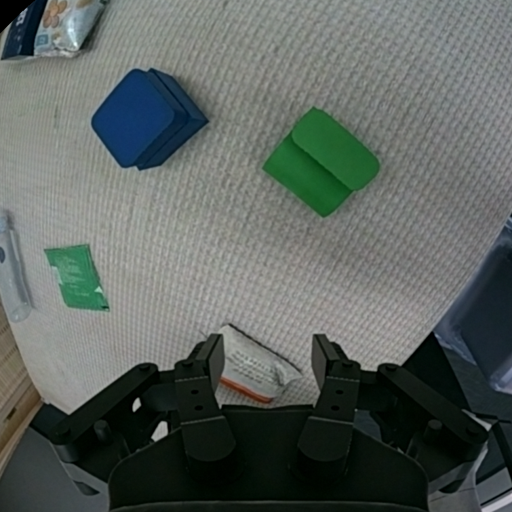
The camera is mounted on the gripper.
### With respect to the gripper, is the blue block at column 138, row 108 located on the left or on the right?
left

### How far in the gripper's pointing direction does the green flat packet at column 62, row 262 lie beyond the fingertips?
14.7 cm

### Would the blue block at column 138, row 108 remain out ahead of the end effector after it moves 1 cm forward? (Y/N)
Y

### The gripper should point straight at the green flat packet at column 62, row 262. How far must it move in each in-plane direction?
28.1 cm left / 4.8 cm up

### Gripper pointing at the green block at column 299, row 165 with under 5 cm of offset from its axis? (Y/N)
N

### Shift needed to aim at the spot at pixel column 306, row 367, excluding any forward motion?
4.6 cm right / 9.7 cm down

### Going 20 cm along the direction the fingers point: short of the clear plastic bottle at column 5, row 246 still? (Y/N)
N

### What planar nudge makes the fingers point straight at the clear plastic bottle at column 5, row 246?
38.5 cm left / 8.3 cm up

